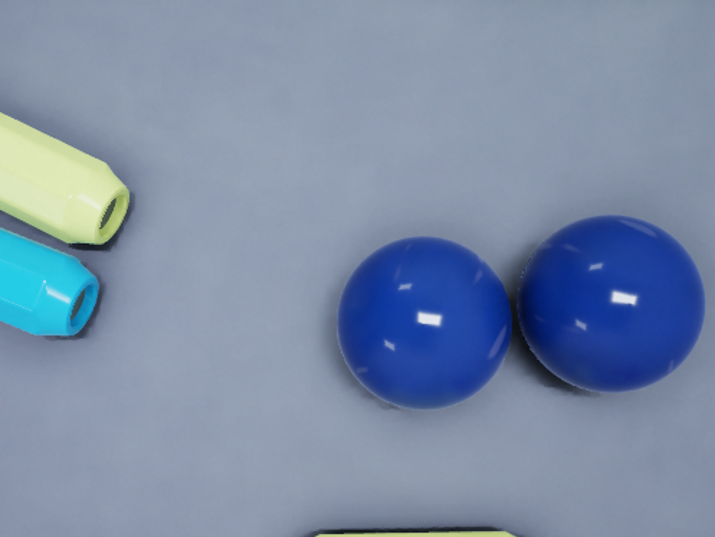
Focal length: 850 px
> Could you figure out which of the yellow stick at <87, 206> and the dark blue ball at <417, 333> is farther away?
the yellow stick
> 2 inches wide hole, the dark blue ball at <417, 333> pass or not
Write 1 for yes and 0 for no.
1
